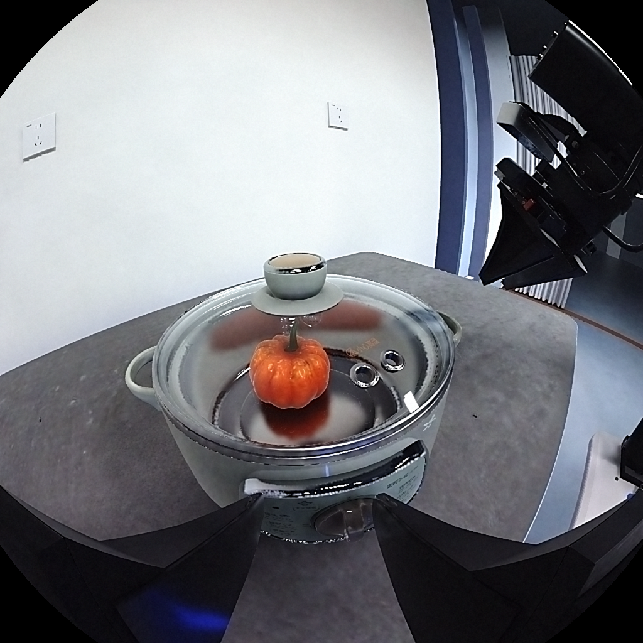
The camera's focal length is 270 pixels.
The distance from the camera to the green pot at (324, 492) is 0.11 m.
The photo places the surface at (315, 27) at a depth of 0.49 m.
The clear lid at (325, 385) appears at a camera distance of 0.13 m.
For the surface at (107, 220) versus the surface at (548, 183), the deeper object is the surface at (107, 220).
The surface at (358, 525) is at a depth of 0.11 m.
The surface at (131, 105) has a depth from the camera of 0.35 m.
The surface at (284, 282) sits 0.17 m from the camera.
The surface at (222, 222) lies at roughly 0.63 m from the camera.
